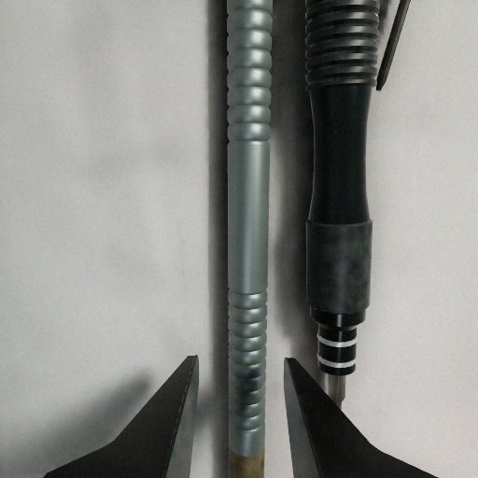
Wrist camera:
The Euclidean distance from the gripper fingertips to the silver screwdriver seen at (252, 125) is 4.5 cm.
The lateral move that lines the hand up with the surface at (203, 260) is 0.8 cm left.
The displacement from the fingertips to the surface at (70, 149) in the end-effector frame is 3.5 cm left, 4.0 cm up and 1.5 cm forward.
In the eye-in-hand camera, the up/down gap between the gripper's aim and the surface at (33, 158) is 3.8 cm up.
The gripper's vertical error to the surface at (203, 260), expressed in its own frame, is 1.7 cm up.
